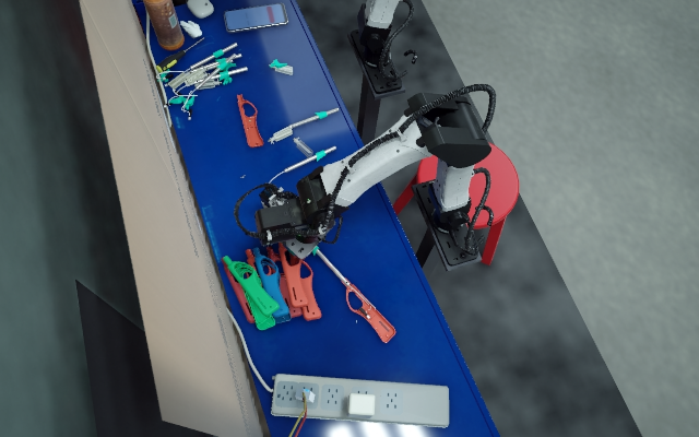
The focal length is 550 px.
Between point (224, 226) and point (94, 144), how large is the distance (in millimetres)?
660

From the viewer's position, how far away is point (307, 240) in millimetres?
1012

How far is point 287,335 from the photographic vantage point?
3.543ft

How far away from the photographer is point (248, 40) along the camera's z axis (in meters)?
1.378

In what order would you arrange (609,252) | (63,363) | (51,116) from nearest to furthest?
(63,363) → (51,116) → (609,252)

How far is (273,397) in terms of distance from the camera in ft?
3.300

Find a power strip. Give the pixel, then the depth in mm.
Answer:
(333, 398), 1010 mm

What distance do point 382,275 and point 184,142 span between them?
54.5 centimetres

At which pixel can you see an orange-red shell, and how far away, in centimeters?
(314, 308), 108.7 centimeters

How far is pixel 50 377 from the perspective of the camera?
2.831 ft

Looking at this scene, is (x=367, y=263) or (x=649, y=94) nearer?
(x=367, y=263)

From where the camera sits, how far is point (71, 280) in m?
1.077

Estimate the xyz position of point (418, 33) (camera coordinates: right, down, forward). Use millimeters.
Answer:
(303, -810, 2393)

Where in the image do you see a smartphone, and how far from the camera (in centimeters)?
[250,15], 140.0 centimeters

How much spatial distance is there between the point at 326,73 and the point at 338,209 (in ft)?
1.913

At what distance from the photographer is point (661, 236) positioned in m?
2.051

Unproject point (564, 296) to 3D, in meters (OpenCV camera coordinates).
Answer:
(0.757, 0.275, 1.930)

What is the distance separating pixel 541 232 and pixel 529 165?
0.284 meters

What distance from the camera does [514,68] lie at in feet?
7.695

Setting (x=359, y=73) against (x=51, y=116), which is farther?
(x=359, y=73)
